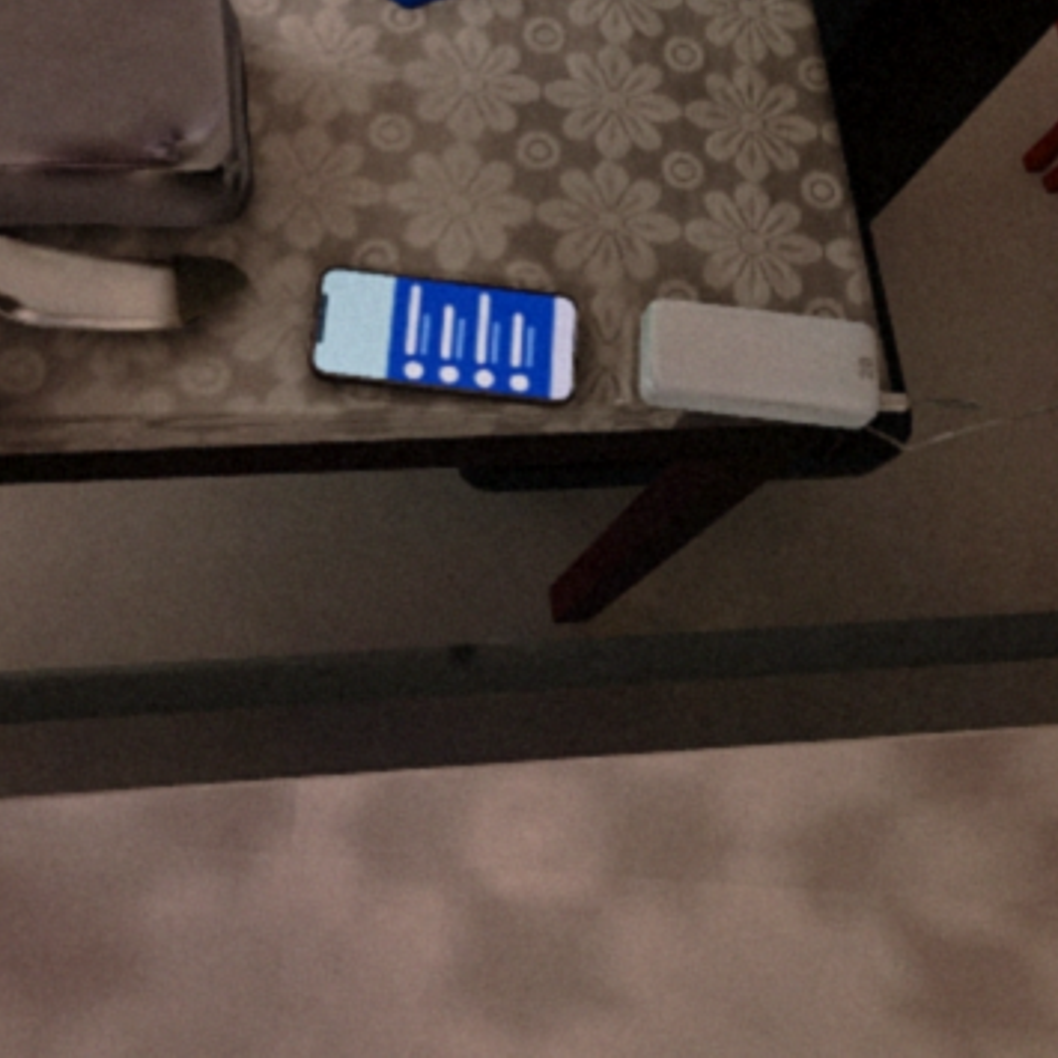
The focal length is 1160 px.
How wide do my fingers need to spread to hold the white power bank near (701, 374) in millimetres? Digits only.

70

Can you measure the smartphone near (487, 320) to the white power bank near (701, 374) in millimetres? Digits only.

138

How long is it, the smartphone near (487, 320) in millimetres? Digits only.

167

What's the overall length of the white power bank near (701, 374) in millimetres? Digits only.

152

